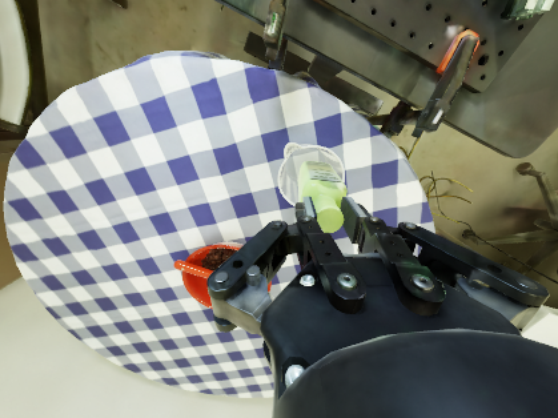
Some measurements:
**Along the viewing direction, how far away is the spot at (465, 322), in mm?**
Approximately 66mm

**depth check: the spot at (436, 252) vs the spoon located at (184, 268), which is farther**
The spoon located at (184, 268)

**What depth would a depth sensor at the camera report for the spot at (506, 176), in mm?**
Approximately 1078mm

